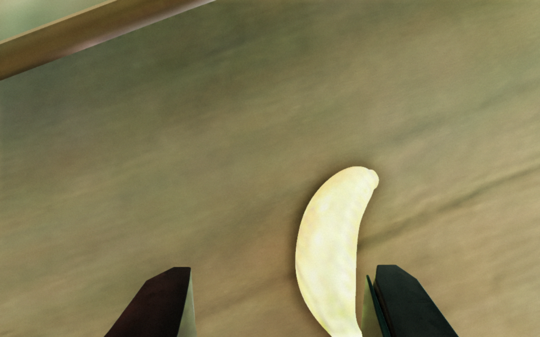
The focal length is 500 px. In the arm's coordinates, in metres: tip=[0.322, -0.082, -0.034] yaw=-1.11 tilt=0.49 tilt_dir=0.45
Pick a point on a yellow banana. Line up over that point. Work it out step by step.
Yellow banana: pixel (335, 311)
Where the gripper would land: (275, 253)
Gap right in the picture: about 0.023 m
Gap up in the picture: about -0.018 m
Picture right, in the arm's axes = (cos(yaw), sin(yaw)) = (cos(-1.11), sin(-1.11)) = (0.445, -0.896)
Picture up, in the arm's axes = (-sin(yaw), cos(yaw)) = (0.896, 0.445)
Move = gap right * picture right + gap up * picture up = 0.023 * (0.445, -0.896) + (-0.018) * (0.896, 0.445) = (-0.006, -0.029) m
Target = tip + move = (0.322, -0.082) + (-0.006, -0.029) = (0.316, -0.111) m
Length of the move = sqrt((-0.006)^2 + (-0.029)^2) = 0.030 m
Already lined up (within 0.02 m)? 0.030 >= 0.02, so no
